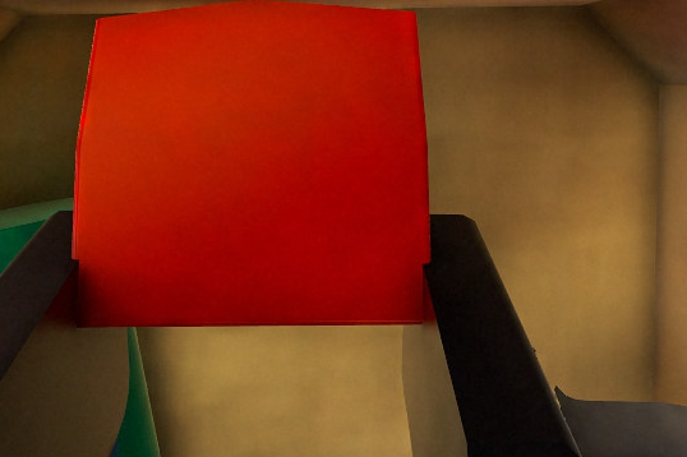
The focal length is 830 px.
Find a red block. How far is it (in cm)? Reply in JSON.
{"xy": [196, 167], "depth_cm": 6.7}
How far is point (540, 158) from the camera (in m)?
0.144
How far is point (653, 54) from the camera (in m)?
0.135
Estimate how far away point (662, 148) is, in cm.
14.3
